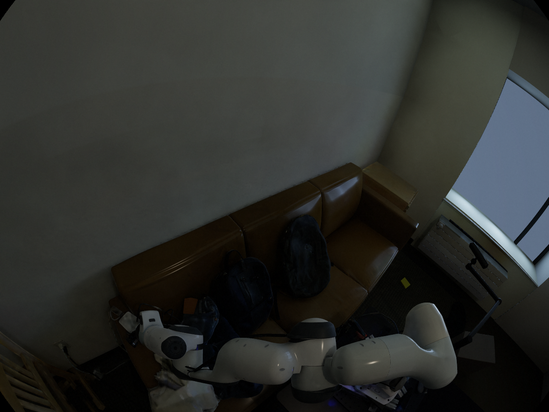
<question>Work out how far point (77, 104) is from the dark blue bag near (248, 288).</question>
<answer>Best guess: 0.907 metres.</answer>
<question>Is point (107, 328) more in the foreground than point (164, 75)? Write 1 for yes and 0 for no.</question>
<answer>0</answer>
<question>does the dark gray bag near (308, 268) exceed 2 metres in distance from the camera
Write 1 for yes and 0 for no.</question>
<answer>0</answer>
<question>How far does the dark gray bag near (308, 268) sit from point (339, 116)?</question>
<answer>About 0.910 metres, straight-line.</answer>
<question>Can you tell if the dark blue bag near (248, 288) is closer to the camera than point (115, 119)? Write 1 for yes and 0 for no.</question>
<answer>0</answer>
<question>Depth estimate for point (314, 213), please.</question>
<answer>It's about 1.337 metres away.</answer>
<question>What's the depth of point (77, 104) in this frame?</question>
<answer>Roughly 0.365 metres from the viewpoint.</answer>
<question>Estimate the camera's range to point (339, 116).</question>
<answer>Around 1.244 metres.</answer>
